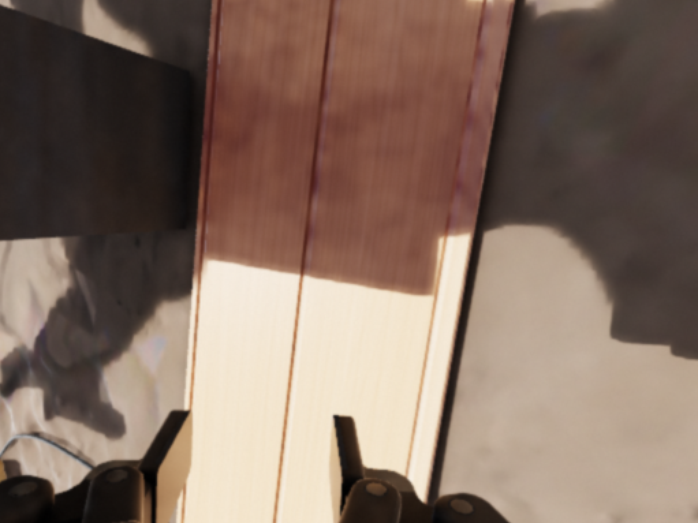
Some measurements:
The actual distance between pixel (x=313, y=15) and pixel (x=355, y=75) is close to fifty-three millimetres.
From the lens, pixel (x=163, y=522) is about one hundred nineteen millimetres away.
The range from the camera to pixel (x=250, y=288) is three hundred fifty-two millimetres.
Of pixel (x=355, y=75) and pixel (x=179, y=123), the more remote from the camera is pixel (x=179, y=123).
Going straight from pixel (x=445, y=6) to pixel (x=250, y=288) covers two hundred twenty-nine millimetres.
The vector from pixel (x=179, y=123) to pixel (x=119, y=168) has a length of seventy millimetres.
